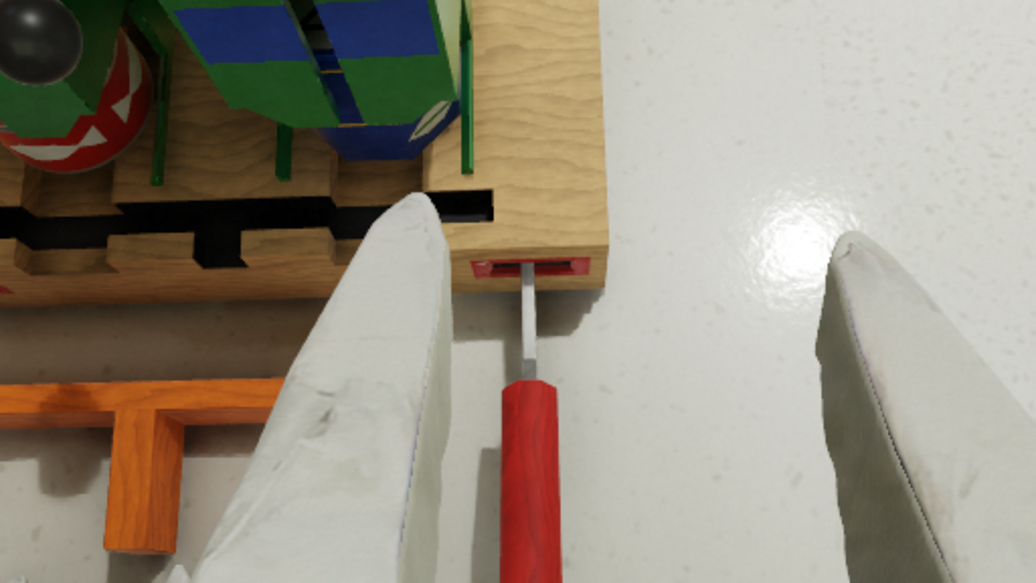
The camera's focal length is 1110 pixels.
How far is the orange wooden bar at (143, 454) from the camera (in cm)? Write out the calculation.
Physical size ~ 5.7 cm
Edges: (142, 381), (146, 554)
Size in pixels = sqrt((146 - 142)**2 + (554 - 381)**2) = 173 px
Depth = focal length * physical size / size in pixels = 1110 * 5.7 / 173 = 36.6 cm
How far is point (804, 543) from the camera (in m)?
0.376
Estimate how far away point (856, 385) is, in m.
0.102
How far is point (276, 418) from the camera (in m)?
0.094
